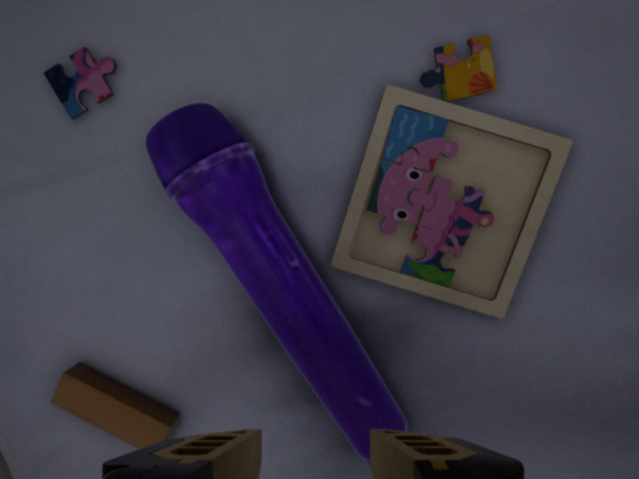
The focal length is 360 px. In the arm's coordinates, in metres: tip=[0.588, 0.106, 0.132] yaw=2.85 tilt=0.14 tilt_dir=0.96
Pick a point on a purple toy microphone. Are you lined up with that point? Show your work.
Purple toy microphone: at (247, 228)
Spot straight below the gripper: (320, 382)
Gap right in the picture ≈ -0.036 m
Gap up in the picture ≈ 0.082 m
Picture right, in the arm's axes = (cos(yaw), sin(yaw)) = (cos(2.85), sin(2.85)) = (-0.958, 0.287)
Picture up, in the arm's axes = (-sin(yaw), cos(yaw)) = (-0.287, -0.958)
Move = gap right × picture right + gap up × picture up = -0.036 × (-0.958, 0.287) + 0.082 × (-0.287, -0.958) = (0.011, -0.089) m
Goal = tip + move = (0.588, 0.106) + (0.011, -0.089) = (0.599, 0.017) m
Length of the move = √(0.011² + (-0.089)²) = 0.090 m
Lined up (within 0.02 m)? 0.090 ≥ 0.02, so no
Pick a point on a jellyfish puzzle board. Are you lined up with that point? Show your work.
Jellyfish puzzle board: at (499, 165)
Spot straight below the gripper: (320, 382)
Gap right in the picture ≈ 0.101 m
Gap up in the picture ≈ 0.115 m
Picture right, in the arm's axes = (cos(yaw), sin(yaw)) = (cos(2.85), sin(2.85)) = (-0.958, 0.287)
Picture up, in the arm's axes = (-sin(yaw), cos(yaw)) = (-0.287, -0.958)
Move = gap right × picture right + gap up × picture up = 0.101 × (-0.958, 0.287) + 0.115 × (-0.287, -0.958) = (-0.130, -0.081) m
Goal = tip + move = (0.588, 0.106) + (-0.130, -0.081) = (0.458, 0.025) m
Length of the move = √((-0.130)² + (-0.081)²) = 0.153 m
Lined up (within 0.02 m)? 0.153 ≥ 0.02, so no
